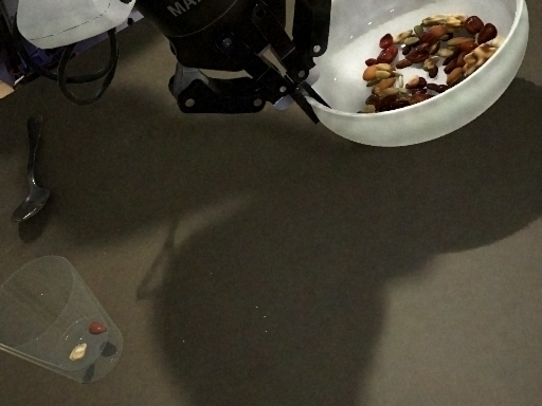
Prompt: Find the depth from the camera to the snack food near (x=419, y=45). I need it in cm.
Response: 52.8 cm

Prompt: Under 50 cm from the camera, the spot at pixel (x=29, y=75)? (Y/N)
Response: N

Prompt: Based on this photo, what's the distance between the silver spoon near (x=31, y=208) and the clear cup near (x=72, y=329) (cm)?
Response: 25.5 cm

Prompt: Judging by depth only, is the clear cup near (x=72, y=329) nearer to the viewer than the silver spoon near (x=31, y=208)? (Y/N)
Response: Y

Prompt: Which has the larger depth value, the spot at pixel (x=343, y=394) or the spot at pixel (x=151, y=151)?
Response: the spot at pixel (x=151, y=151)

